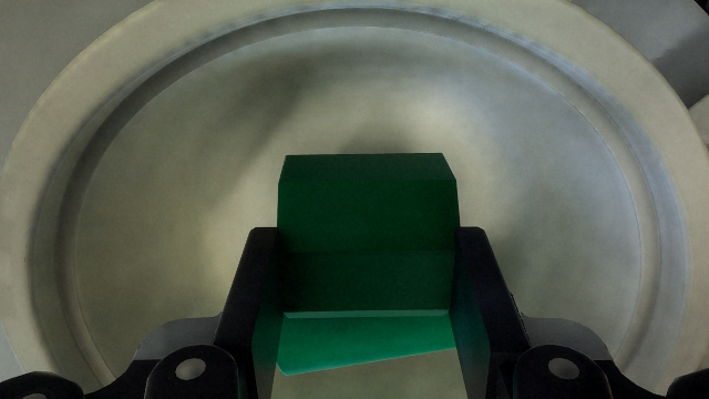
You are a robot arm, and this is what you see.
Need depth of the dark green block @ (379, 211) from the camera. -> 4.3 inches.
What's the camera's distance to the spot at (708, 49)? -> 5.7 inches.
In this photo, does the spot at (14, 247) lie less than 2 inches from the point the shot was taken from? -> No.
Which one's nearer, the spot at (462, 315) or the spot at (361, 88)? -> The spot at (462, 315).
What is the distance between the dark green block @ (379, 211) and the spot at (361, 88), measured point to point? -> 1.8 inches.
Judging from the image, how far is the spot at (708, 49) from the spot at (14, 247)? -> 7.0 inches.
